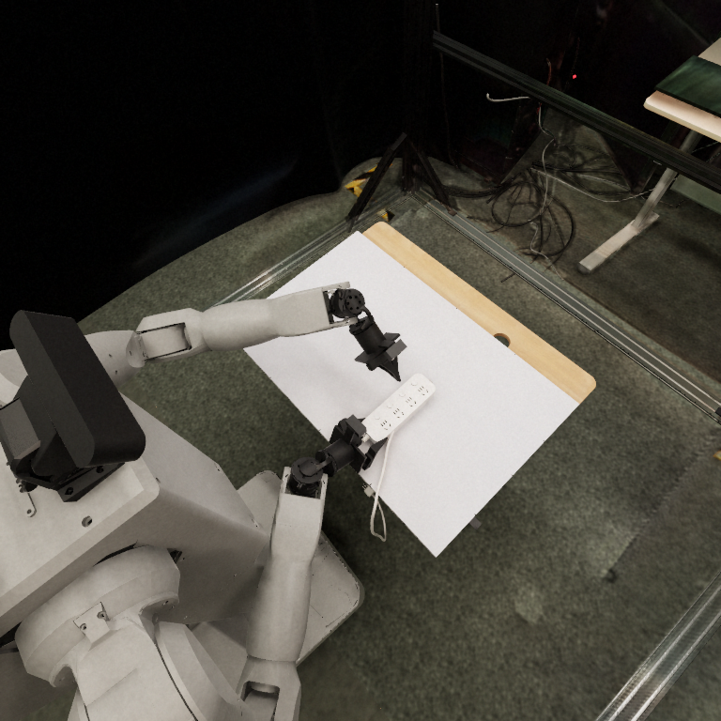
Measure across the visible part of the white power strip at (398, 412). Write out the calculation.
Physical span ~ 7.0 cm
Edge pixels: (386, 399), (406, 421)
Span in the image = sqrt((406 - 386)**2 + (421 - 399)**2) = 30 px
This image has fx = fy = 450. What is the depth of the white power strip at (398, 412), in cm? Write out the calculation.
Distance from the camera = focal length * physical span / span in the image = 450 * 7.0 / 30 = 105.0 cm
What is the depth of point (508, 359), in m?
1.150
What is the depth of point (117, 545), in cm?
44.3
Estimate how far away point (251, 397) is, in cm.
186.3
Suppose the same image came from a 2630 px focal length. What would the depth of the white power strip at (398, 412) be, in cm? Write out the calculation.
Distance from the camera = focal length * physical span / span in the image = 2630 * 7.0 / 30 = 613.7 cm
